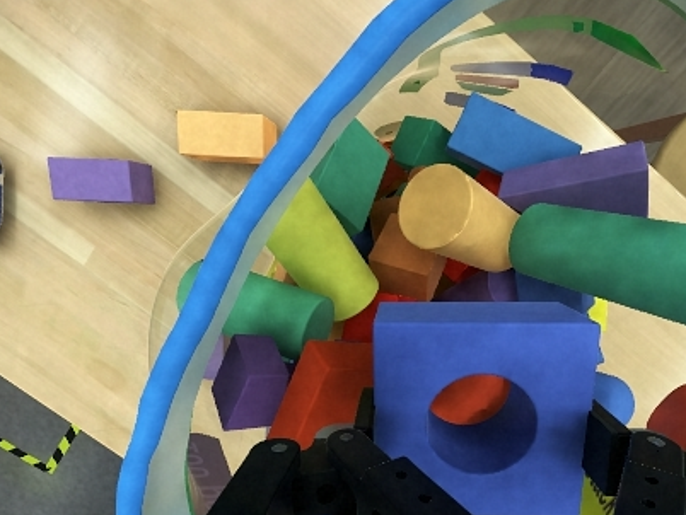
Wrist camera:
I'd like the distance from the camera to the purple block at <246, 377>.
16.5 cm.
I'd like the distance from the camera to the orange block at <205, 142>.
37.8 cm.
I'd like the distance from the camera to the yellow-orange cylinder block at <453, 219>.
17.4 cm.
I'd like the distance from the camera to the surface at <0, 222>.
44.8 cm.
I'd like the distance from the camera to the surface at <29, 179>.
45.3 cm.
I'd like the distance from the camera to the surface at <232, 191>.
42.1 cm.
